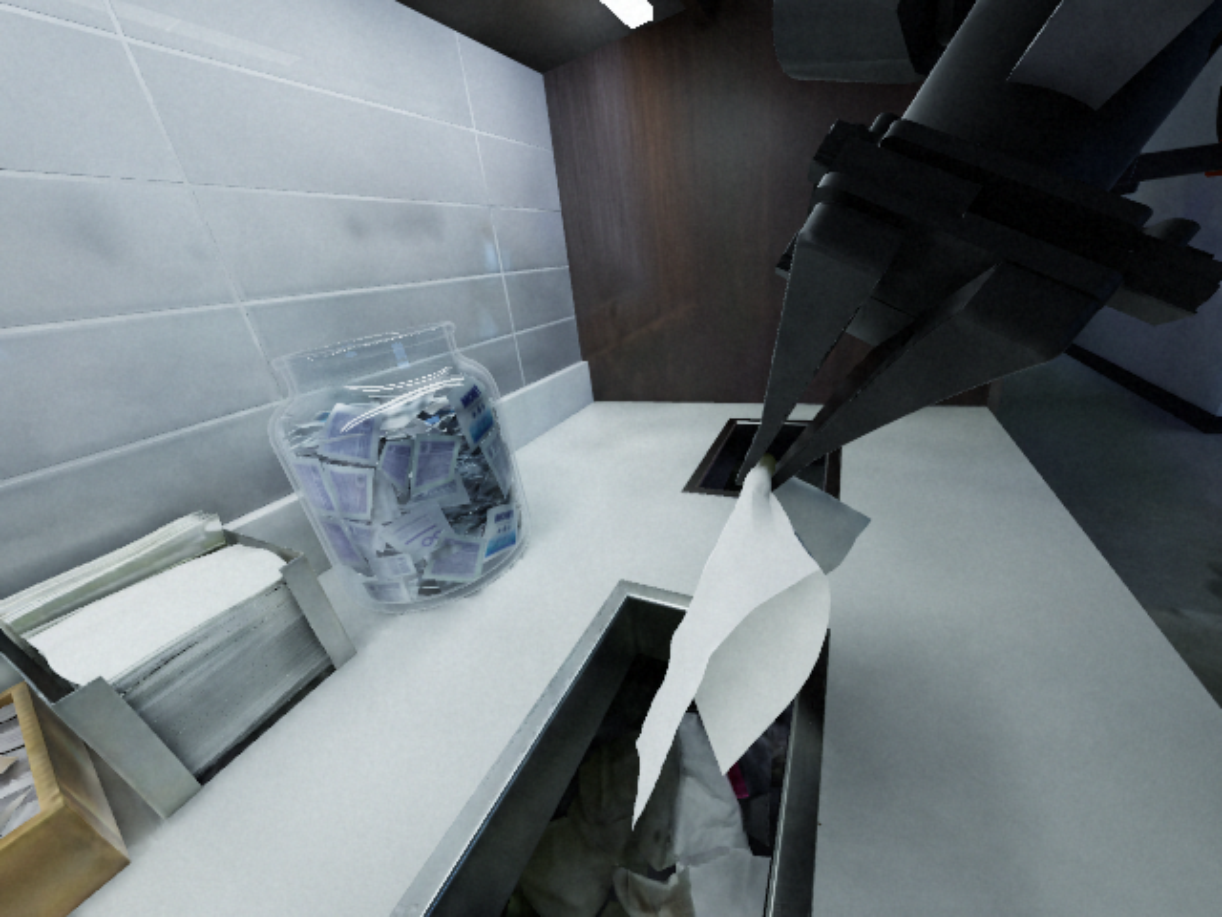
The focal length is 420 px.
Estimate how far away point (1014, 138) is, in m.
0.10
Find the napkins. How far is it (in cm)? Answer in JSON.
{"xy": [188, 530], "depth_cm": 37.8}
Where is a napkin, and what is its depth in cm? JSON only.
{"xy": [84, 650], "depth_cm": 27.3}
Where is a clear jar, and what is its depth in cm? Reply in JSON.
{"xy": [422, 497], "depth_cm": 37.5}
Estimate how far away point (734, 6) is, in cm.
61.8
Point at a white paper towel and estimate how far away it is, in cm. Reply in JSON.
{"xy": [758, 566], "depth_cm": 15.2}
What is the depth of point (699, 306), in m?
0.82
